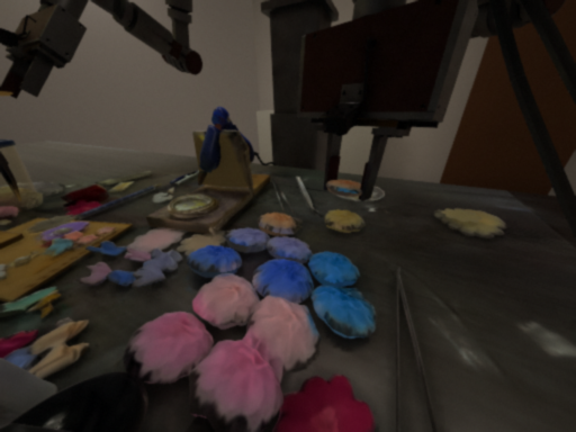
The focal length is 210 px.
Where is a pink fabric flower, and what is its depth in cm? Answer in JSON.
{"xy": [218, 303], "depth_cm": 14.7}
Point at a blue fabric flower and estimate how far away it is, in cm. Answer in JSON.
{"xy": [338, 264], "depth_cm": 18.6}
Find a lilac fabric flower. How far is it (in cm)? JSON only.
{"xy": [254, 240], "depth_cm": 22.1}
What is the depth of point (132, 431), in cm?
9.7
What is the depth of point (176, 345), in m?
0.123
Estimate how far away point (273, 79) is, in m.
0.541
